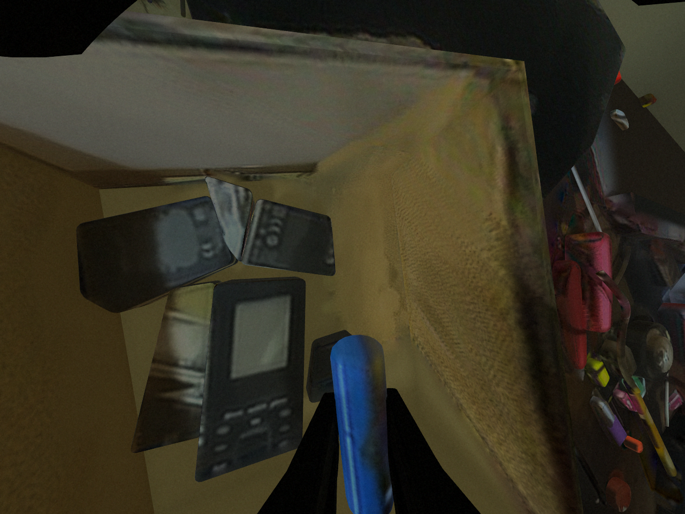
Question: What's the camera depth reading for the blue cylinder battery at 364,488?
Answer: Roughly 8.0 cm.

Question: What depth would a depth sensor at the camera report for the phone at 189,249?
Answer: Roughly 12.2 cm.

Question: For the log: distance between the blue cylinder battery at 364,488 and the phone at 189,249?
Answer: Roughly 13.0 cm.

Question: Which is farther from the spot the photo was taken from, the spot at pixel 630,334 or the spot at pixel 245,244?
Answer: The spot at pixel 630,334.

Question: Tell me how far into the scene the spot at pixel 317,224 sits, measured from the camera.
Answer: Roughly 13.0 cm.

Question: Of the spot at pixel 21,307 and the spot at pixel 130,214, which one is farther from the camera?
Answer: The spot at pixel 130,214.

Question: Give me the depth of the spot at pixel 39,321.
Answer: Roughly 8.9 cm.

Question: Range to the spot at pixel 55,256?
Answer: Roughly 10.0 cm.

